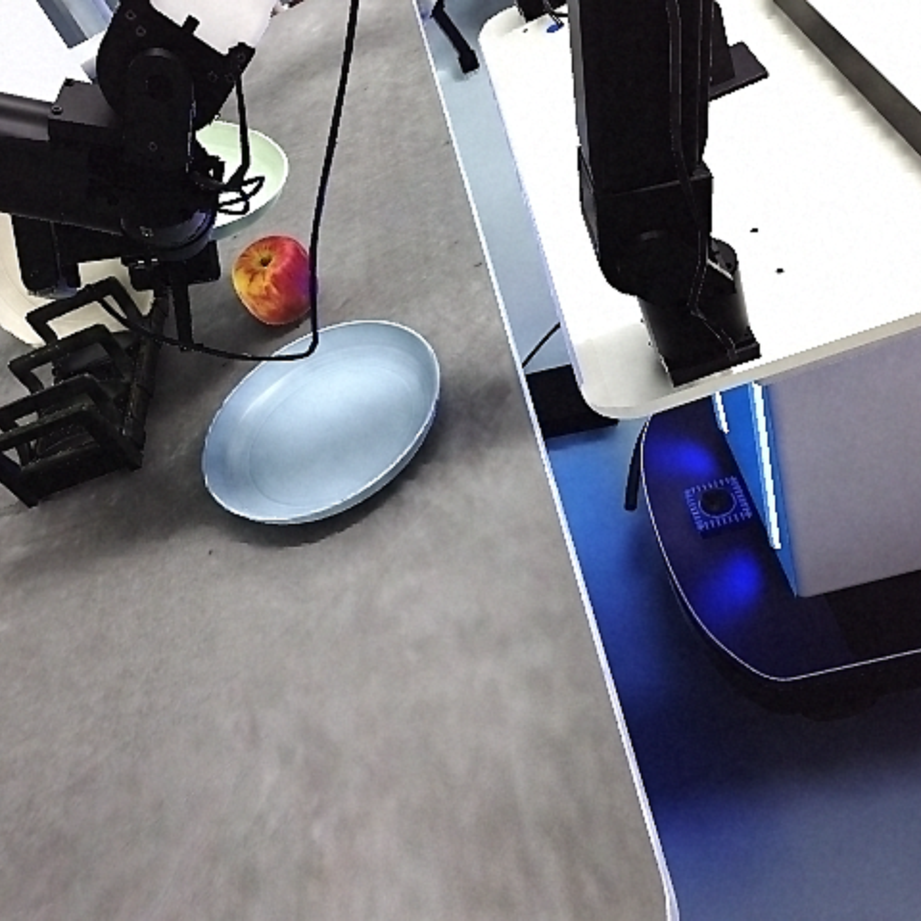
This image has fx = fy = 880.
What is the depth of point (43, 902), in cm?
51.4
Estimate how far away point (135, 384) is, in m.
0.796
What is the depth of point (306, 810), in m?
0.482
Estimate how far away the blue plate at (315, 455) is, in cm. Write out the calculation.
True span ≈ 19.4 cm
Edge pixels: (207, 489), (437, 362)
Span in the image = √((437 − 207)² + (489 − 362)²) = 263 px
Depth = focal length × true span ÷ span in the image = 880 × 19.4 ÷ 263 = 64.9 cm
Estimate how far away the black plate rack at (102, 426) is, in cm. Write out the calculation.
True span ≈ 16.7 cm
Edge pixels: (34, 506), (109, 332)
Span in the image = √((109 − 34)² + (506 − 332)²) = 189 px
Depth = focal length × true span ÷ span in the image = 880 × 16.7 ÷ 189 = 77.8 cm
